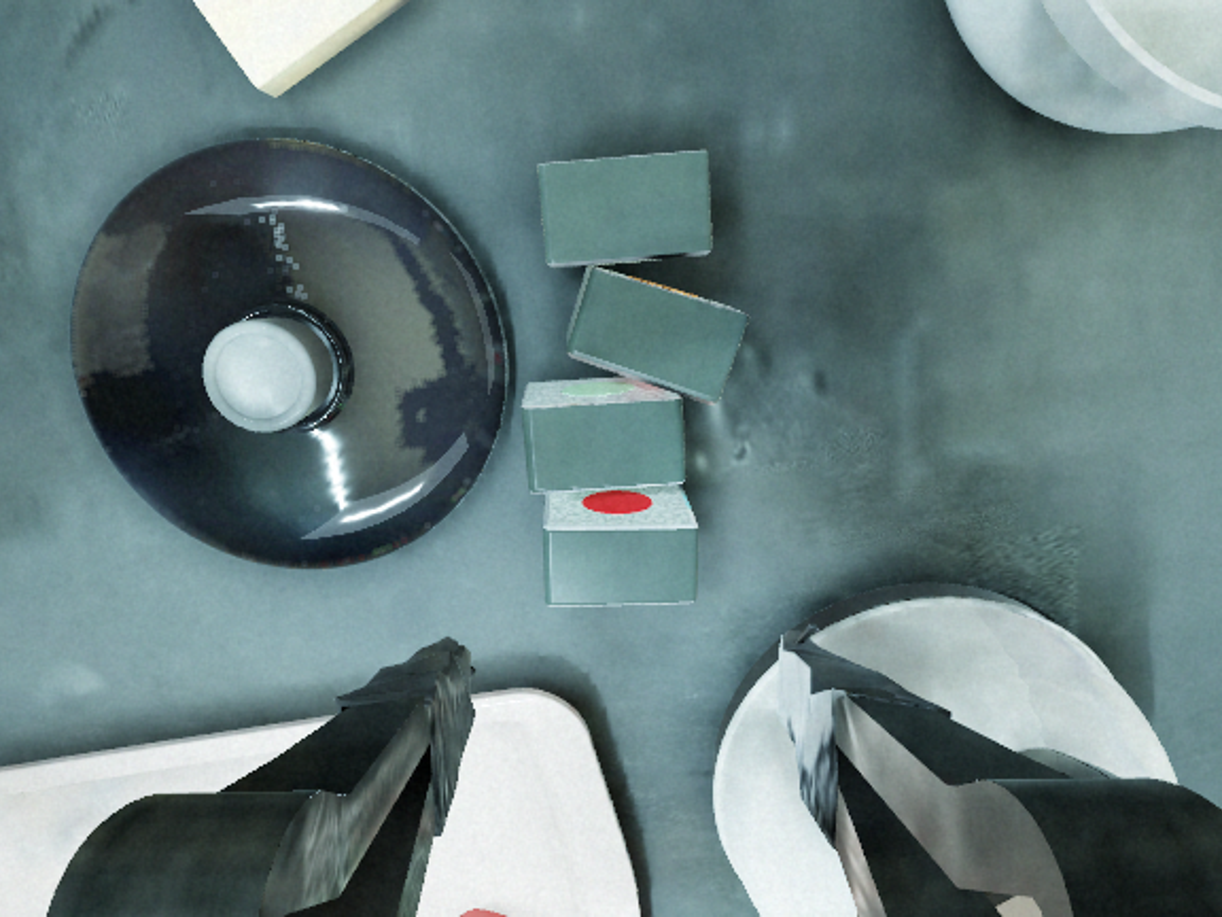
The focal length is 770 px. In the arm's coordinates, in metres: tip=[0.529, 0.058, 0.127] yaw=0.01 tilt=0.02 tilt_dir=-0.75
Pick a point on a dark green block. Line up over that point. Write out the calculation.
Dark green block: pixel (565, 425)
Where the gripper would land: (617, 579)
Offset right in the picture ≈ -0.013 m
Offset up in the picture ≈ 0.038 m
Picture right, in the arm's axes = (cos(yaw), sin(yaw)) = (cos(0.01), sin(0.01)) = (1.000, 0.010)
Picture up, in the arm's axes = (-sin(yaw), cos(yaw)) = (-0.010, 1.000)
Move = offset right × picture right + offset up × picture up = -0.013 × (1.000, 0.010) + 0.038 × (-0.010, 1.000) = (-0.013, 0.038) m
Target = tip + move = (0.529, 0.058) + (-0.013, 0.038) = (0.516, 0.096) m
Distance to move = √((-0.013)² + 0.038²) = 0.040 m
Lined up already (within 0.02 m)? 0.040 ≥ 0.02, so no
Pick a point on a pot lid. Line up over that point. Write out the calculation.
Pot lid: pixel (268, 385)
Where the gripper would land: (617, 579)
Offset right in the picture ≈ -0.082 m
Offset up in the picture ≈ 0.048 m
Picture right, in the arm's axes = (cos(yaw), sin(yaw)) = (cos(0.01), sin(0.01)) = (1.000, 0.010)
Picture up, in the arm's axes = (-sin(yaw), cos(yaw)) = (-0.010, 1.000)
Move = offset right × picture right + offset up × picture up = -0.082 × (1.000, 0.010) + 0.048 × (-0.010, 1.000) = (-0.082, 0.047) m
Target = tip + move = (0.529, 0.058) + (-0.082, 0.047) = (0.447, 0.105) m
Distance to move = √((-0.082)² + 0.047²) = 0.095 m
Lined up already (within 0.02 m)? 0.095 ≥ 0.02, so no
